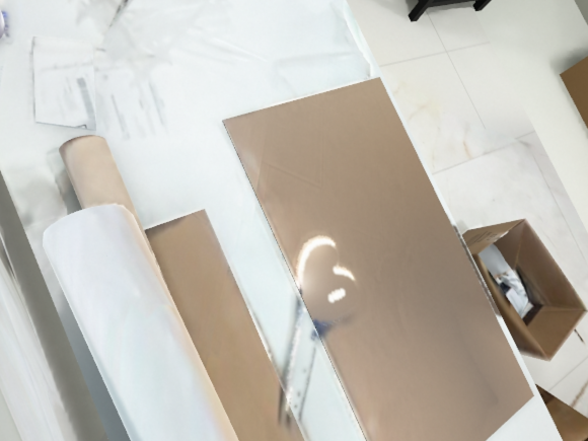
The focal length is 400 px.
Depth reading at the brown sheet at pixel (x=351, y=181)? Answer: 58.6 cm
Depth reading at point (x=487, y=275)? Answer: 149.5 cm
Depth reading at point (x=289, y=102)? Answer: 58.8 cm
Depth reading at point (x=386, y=229)? Answer: 58.3 cm
